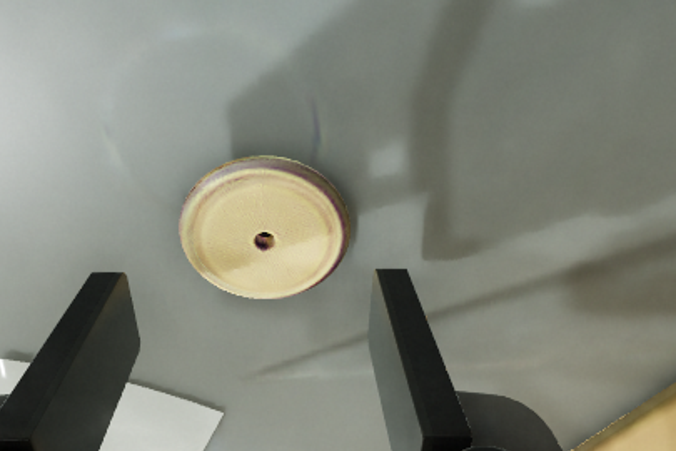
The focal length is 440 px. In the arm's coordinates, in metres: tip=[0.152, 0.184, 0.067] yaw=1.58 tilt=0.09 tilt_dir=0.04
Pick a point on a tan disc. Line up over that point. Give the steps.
Tan disc: at (311, 201)
Spot straight below the gripper: (256, 267)
Offset right in the picture ≈ 0.013 m
Offset up in the picture ≈ 0.019 m
Picture right, in the arm's axes = (cos(yaw), sin(yaw)) = (cos(1.58), sin(1.58)) = (-0.009, 1.000)
Picture up, in the arm's axes = (-sin(yaw), cos(yaw)) = (-1.000, -0.009)
Move = offset right × picture right + offset up × picture up = 0.013 × (-0.009, 1.000) + 0.019 × (-1.000, -0.009) = (-0.019, 0.013) m
New position = tip + move = (0.152, 0.184) + (-0.019, 0.013) = (0.133, 0.197) m
Distance to move = √((-0.019)² + 0.013²) = 0.023 m
Lined up before the move (within 0.02 m)? 0.023 ≥ 0.02, so no
